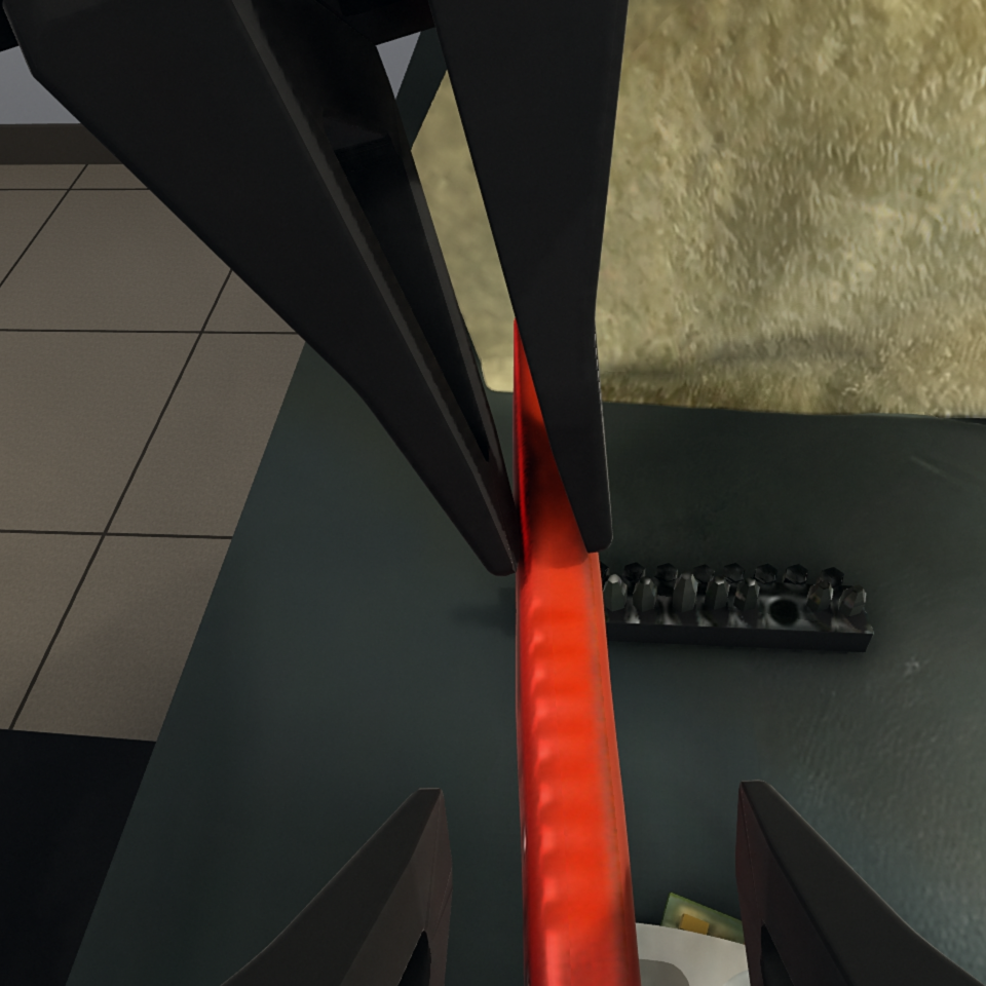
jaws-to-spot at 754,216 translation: right 48 mm, up 46 mm, forward 184 mm
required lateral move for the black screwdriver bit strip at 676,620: right
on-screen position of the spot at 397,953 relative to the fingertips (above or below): below
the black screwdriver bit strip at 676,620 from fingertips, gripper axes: right 22 mm, down 41 mm, forward 110 mm
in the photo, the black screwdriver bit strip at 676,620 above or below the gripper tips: above
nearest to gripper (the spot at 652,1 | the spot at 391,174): the spot at 391,174
